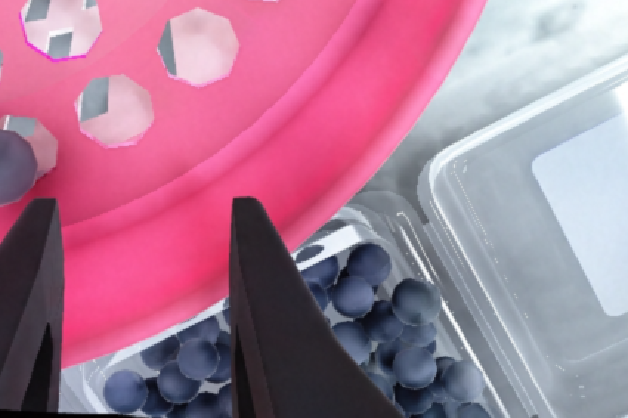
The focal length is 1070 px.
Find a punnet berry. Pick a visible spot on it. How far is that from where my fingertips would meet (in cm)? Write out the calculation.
Where the fingertips would meet: pixel (146, 231), depth: about 13.3 cm
Punnet berry: pixel (358, 294), depth: about 31.5 cm
Ahead = object depth - fingertip depth = 31.5 - 13.3 = 18.2 cm
Right of the fingertips: about 5.7 cm
Down from the fingertips: about 3.7 cm
Total distance = sqrt(ahead^2 + right^2 + down^2) = sqrt(18.2^2 + 5.7^2 + 3.7^2) = 19.4 cm
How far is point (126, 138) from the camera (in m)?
0.203
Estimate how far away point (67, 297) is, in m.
0.180
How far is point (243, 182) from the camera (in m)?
0.182
